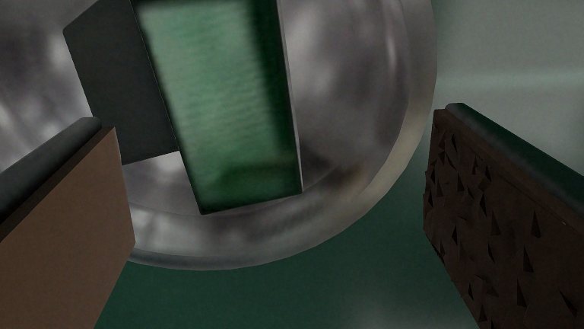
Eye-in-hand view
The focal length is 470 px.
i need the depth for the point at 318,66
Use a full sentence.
The estimated depth of the point at 318,66 from the camera is 20.5 centimeters.
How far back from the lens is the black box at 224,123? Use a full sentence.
The distance between the lens and the black box at 224,123 is 17.2 centimeters.
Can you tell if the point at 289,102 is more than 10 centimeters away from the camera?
Yes
